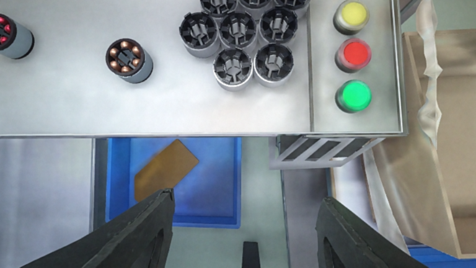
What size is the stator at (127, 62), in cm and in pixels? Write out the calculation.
True size ≈ 3.4 cm
Endpoints: (115, 75), (143, 47)
Apparent size = √((143 − 115)² + (75 − 47)²) = 40 px
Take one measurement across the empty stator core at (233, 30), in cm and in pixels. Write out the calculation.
True size ≈ 3.5 cm
Endpoints: (218, 29), (257, 33)
Apparent size = √((257 − 218)² + (33 − 29)²) = 39 px
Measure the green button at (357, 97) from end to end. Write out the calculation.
True size ≈ 2.2 cm
Endpoints: (346, 86), (364, 104)
Apparent size = √((364 − 346)² + (104 − 86)²) = 25 px
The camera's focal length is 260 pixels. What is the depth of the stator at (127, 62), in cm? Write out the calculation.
Distance = focal length × true size ÷ apparent size = 260 × 3.4 ÷ 40 = 22.1 cm
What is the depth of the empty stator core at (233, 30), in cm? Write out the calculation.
Distance = focal length × true size ÷ apparent size = 260 × 3.5 ÷ 39 = 23.3 cm
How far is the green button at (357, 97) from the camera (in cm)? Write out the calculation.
Distance = focal length × true size ÷ apparent size = 260 × 2.2 ÷ 25 = 22.9 cm
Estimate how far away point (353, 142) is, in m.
0.263
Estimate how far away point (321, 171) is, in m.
0.900
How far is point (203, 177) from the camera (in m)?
1.044
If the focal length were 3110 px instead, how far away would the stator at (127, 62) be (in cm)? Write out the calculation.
Distance = focal length × true size ÷ apparent size = 3110 × 3.4 ÷ 40 = 264.4 cm
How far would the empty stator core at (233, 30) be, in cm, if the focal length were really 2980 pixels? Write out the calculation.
Distance = focal length × true size ÷ apparent size = 2980 × 3.5 ÷ 39 = 267.4 cm
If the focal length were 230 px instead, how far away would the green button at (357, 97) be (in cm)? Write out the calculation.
Distance = focal length × true size ÷ apparent size = 230 × 2.2 ÷ 25 = 20.2 cm
